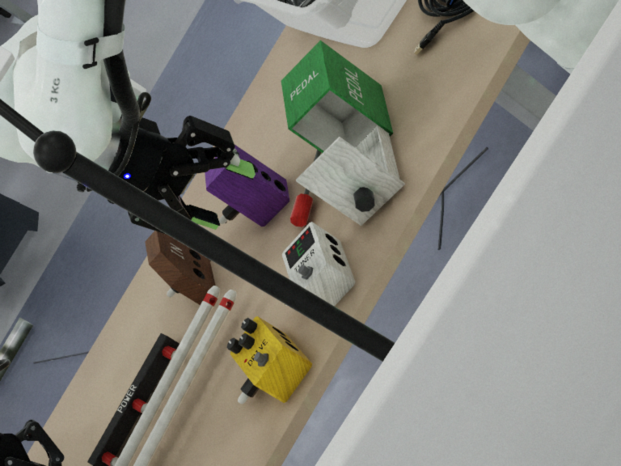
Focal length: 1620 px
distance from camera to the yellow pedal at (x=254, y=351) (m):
1.8
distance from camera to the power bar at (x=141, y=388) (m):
2.0
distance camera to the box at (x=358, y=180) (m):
1.8
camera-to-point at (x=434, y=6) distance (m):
2.0
